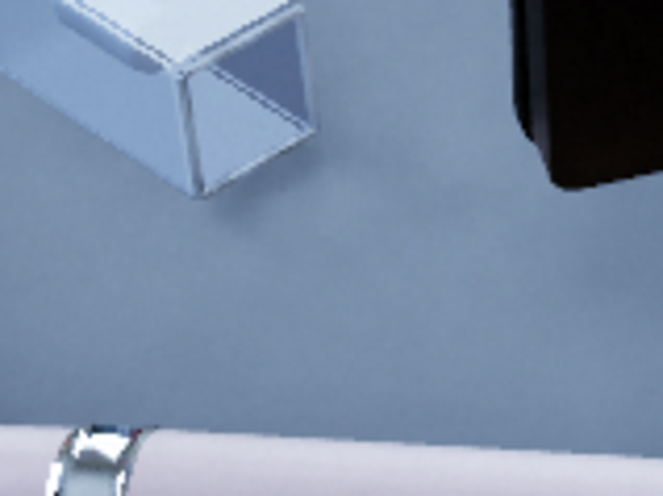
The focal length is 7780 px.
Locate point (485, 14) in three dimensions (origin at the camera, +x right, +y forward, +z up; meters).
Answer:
(0.013, 0.662, 0.020)

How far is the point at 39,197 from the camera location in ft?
2.126

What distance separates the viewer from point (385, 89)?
25.78 inches

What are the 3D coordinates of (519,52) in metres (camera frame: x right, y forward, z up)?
(0.013, 0.519, 0.013)

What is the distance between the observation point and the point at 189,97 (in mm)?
637

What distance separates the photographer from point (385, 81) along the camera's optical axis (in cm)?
65.6

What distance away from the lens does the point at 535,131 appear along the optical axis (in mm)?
522

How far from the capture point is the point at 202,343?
2.066 ft

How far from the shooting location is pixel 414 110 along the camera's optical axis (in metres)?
0.652

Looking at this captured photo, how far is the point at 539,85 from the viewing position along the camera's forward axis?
1.695 feet

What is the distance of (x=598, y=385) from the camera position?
61.9cm

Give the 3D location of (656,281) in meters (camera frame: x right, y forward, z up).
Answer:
(0.026, 0.629, -0.003)
